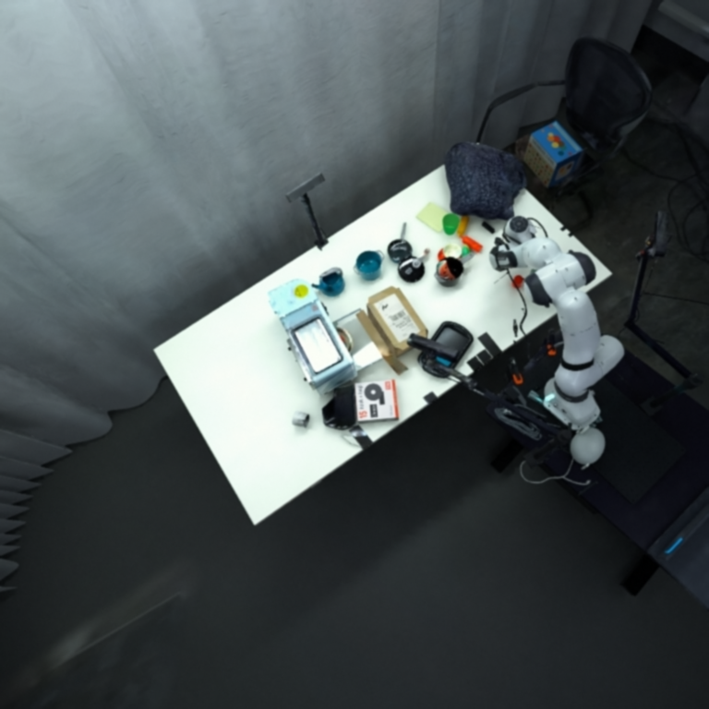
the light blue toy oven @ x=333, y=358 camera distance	6.8ft.
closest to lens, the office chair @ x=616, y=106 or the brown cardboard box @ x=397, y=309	The brown cardboard box.
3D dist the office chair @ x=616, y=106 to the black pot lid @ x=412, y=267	4.6ft.
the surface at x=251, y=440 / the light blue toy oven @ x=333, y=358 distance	1.6ft.
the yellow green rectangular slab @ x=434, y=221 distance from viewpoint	8.1ft.
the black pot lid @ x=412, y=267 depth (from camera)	7.7ft.
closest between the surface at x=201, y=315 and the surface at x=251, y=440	The surface at x=251, y=440.
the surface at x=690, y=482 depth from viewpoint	6.5ft.
